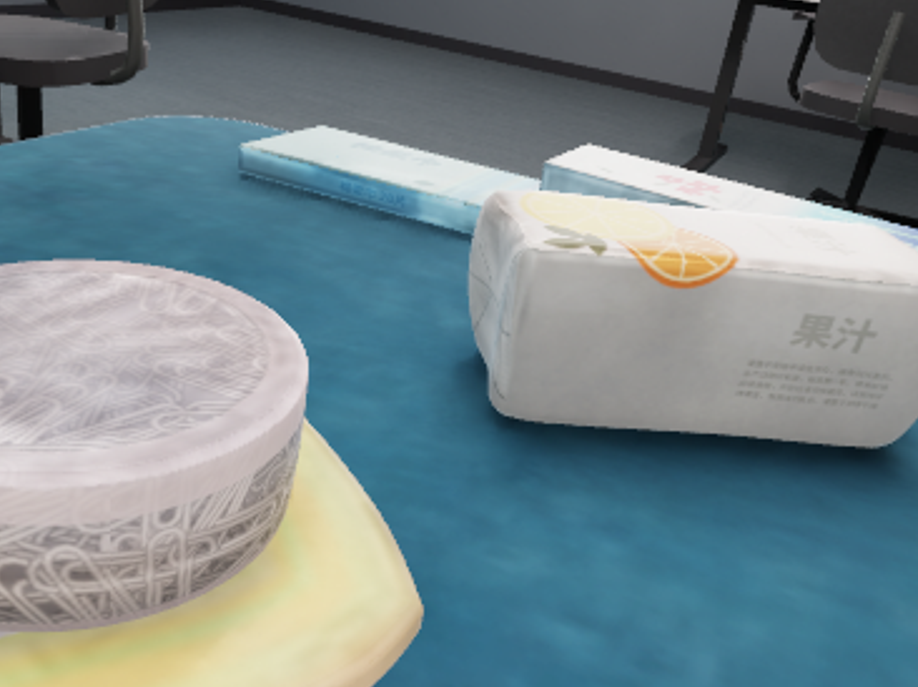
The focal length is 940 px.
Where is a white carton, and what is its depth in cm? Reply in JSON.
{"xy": [580, 299], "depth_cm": 24.8}
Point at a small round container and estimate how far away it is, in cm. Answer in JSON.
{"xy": [31, 605], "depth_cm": 10.6}
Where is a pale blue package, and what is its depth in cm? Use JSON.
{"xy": [457, 186], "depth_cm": 42.5}
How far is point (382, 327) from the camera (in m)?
0.316
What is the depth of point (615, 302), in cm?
24.9
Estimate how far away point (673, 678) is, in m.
0.186
